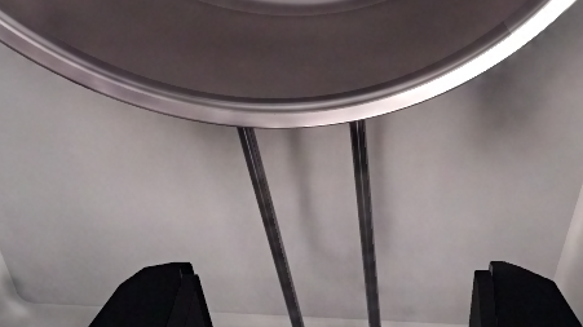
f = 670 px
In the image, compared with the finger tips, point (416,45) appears higher.
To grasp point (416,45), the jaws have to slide right.
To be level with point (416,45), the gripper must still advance 1.3 cm.
